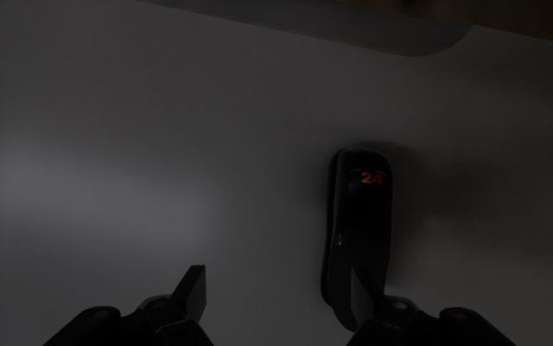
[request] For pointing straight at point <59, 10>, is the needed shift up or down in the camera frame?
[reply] Up.
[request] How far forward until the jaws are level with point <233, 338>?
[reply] 109mm.
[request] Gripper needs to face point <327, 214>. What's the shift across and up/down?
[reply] 40mm right; 12mm up.
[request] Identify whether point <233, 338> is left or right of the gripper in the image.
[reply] Left.
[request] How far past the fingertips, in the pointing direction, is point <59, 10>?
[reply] 114mm.
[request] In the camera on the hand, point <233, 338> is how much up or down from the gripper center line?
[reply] 103mm down.
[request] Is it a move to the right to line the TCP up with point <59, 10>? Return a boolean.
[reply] False
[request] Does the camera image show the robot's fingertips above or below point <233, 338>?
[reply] Above.
